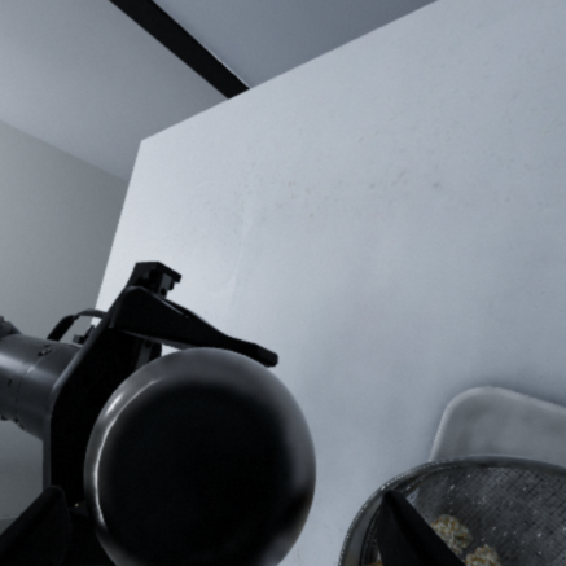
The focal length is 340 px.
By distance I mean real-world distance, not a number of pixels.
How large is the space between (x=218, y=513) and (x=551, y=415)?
21.7cm

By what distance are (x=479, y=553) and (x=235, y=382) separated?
214 mm

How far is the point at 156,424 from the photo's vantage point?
8.9cm

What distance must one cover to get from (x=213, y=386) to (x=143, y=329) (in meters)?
0.071

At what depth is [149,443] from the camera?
0.286 ft

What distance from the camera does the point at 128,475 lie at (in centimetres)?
8.4

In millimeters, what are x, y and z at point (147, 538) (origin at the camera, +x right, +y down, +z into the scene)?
(-36, 67, 79)

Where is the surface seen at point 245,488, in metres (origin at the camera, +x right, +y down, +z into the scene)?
(-0.011, 0.056, 0.086)

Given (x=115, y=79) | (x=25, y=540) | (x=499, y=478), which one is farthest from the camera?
(x=115, y=79)

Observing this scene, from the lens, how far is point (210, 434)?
90 millimetres

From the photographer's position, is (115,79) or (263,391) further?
(115,79)

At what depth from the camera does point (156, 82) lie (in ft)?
4.417

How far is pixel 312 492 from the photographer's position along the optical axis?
96mm

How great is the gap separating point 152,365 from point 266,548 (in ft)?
0.192

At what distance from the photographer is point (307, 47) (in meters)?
1.059

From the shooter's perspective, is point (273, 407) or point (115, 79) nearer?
point (273, 407)

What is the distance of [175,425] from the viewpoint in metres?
0.090

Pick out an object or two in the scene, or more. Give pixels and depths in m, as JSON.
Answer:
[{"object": "metal cup", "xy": [171, 472], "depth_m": 0.085}]
